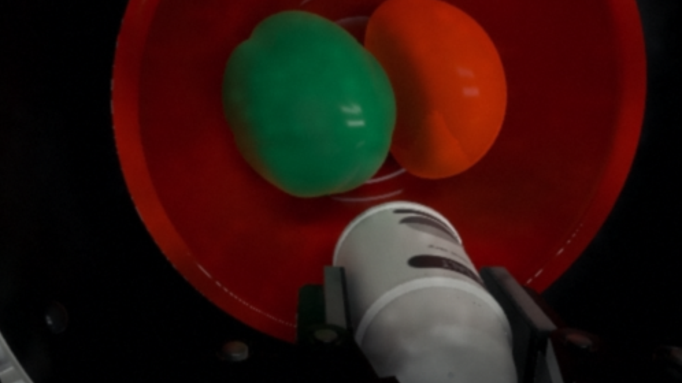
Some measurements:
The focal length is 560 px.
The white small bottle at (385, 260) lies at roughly 5.8 inches from the camera.
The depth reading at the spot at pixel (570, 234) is 7.5 inches.
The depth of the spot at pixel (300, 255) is 8.3 inches.
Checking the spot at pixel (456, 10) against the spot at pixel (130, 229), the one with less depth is the spot at pixel (456, 10).
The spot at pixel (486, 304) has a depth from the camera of 5.2 inches.
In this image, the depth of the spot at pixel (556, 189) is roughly 7.8 inches.
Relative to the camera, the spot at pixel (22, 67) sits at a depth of 5.9 inches.
